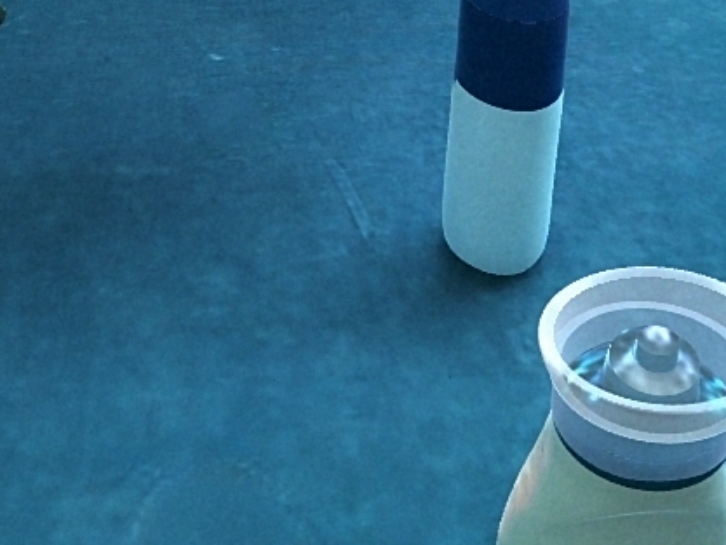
Input: is pixel (568, 202) nearer to camera compared to pixel (98, 68)
Output: yes
Input: How much farther away does pixel (397, 16) sit than pixel (587, 159)? A rough figure will do.
Output: 0.12 meters
Input: Hey, which is nearer the camera, pixel (540, 296) or pixel (622, 65)?
Output: pixel (540, 296)
